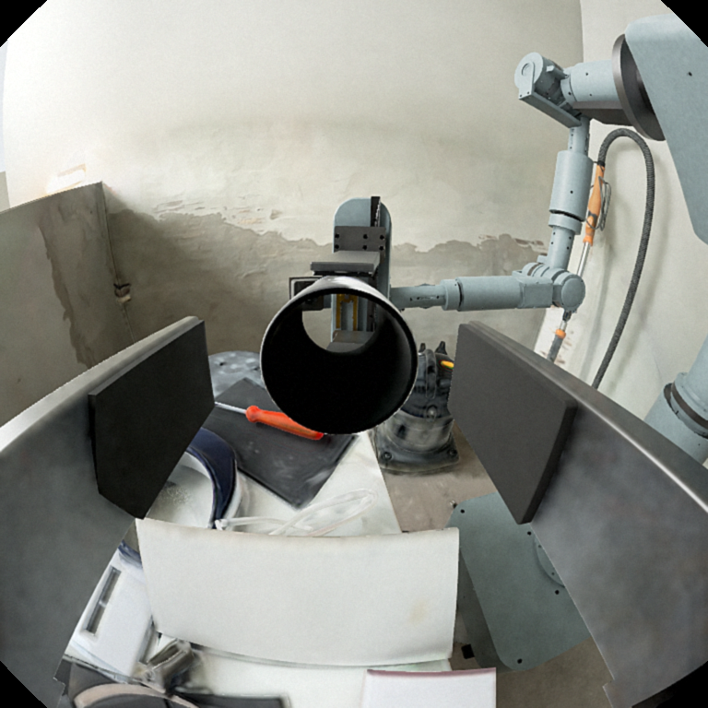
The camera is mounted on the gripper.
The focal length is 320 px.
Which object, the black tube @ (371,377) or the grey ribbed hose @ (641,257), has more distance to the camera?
That's the grey ribbed hose.

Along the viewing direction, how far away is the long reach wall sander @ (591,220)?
The depth is 109 centimetres.

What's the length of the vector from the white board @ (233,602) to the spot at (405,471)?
I'd say 112 centimetres.

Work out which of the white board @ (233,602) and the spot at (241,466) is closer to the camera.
The closer one is the white board @ (233,602).

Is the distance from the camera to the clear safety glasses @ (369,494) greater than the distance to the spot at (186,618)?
yes

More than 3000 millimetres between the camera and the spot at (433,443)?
no

